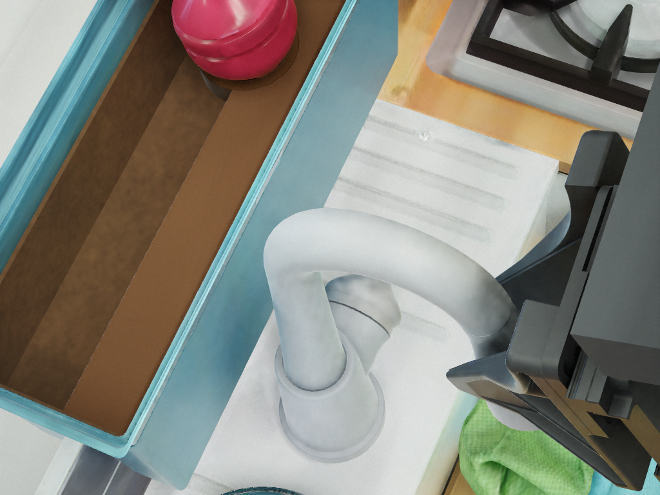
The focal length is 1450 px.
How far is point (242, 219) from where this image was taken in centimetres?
53.9

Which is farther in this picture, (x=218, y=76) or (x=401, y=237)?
(x=218, y=76)

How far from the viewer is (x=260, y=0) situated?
1.913 feet

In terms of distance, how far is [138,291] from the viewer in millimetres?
584

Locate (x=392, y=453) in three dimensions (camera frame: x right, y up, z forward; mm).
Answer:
(29, -95, 671)

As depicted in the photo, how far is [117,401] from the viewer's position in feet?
1.859

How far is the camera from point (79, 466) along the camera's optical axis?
58.9 centimetres

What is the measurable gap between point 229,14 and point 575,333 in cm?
28.0

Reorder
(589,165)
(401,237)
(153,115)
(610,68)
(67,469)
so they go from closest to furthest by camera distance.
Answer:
(589,165), (401,237), (67,469), (153,115), (610,68)

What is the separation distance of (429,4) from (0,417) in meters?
0.709

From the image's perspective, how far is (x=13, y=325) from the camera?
1.914ft

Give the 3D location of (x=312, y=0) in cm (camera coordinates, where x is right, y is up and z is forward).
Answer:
(-0.7, 10.7, 62.9)

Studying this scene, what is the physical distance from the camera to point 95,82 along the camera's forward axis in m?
0.590

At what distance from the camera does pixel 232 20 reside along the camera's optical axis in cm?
58.1

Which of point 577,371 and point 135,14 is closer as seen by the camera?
point 577,371

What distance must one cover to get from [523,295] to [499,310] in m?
0.025

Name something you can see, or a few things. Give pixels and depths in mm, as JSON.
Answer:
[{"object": "gray faucet", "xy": [398, 252], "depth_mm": 474}]

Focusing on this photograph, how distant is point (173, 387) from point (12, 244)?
0.288ft
